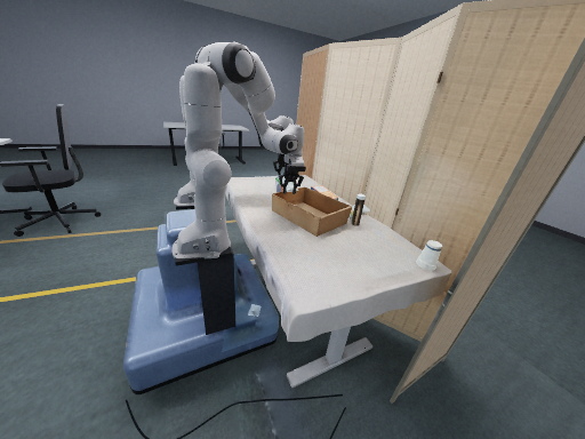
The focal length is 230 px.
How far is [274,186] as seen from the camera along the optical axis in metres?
1.718

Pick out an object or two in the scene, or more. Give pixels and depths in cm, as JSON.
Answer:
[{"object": "cardboard box", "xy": [297, 210], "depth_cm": 117.1}, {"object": "white bottle", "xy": [430, 255], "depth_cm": 93.3}]

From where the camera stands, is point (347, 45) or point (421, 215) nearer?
point (421, 215)

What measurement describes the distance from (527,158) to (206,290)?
1129mm

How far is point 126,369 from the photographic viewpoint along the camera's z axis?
943 millimetres

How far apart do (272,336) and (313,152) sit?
1.431 m

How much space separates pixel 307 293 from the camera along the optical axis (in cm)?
77.5

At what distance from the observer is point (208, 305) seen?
1.005m

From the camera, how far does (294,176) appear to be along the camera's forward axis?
3.868ft

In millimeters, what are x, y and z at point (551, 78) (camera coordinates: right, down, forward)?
(912, -497, 807)

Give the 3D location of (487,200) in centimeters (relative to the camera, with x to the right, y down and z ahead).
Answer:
(86.7, -8.4, 101.9)

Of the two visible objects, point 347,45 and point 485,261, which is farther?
point 347,45

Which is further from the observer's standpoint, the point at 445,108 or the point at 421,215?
the point at 421,215

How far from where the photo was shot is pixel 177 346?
1023 mm

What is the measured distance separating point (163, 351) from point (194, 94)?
1035mm

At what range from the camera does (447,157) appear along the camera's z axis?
1.045m

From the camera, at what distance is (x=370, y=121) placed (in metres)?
1.557

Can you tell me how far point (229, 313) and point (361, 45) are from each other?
5.778 feet
